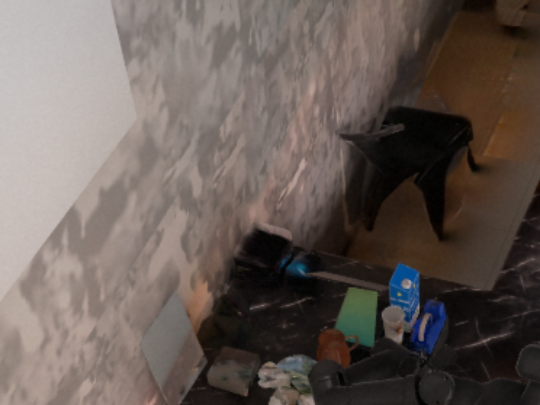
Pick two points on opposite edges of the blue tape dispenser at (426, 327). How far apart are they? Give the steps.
Physical size ≈ 16.9 cm
Edges: (417, 350), (438, 302)
Size in pixels = √((438 - 417)² + (350 - 302)²) = 52 px
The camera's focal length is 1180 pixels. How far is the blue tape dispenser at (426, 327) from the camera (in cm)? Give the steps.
Distance from the camera = focal length · physical size / size in pixels = 1180 · 16.9 / 52 = 383.5 cm
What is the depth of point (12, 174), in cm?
264.9
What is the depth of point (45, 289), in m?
2.984
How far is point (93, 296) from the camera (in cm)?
322.6
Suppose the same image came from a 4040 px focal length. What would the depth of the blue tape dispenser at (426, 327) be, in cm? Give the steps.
Distance from the camera = focal length · physical size / size in pixels = 4040 · 16.9 / 52 = 1313.0 cm
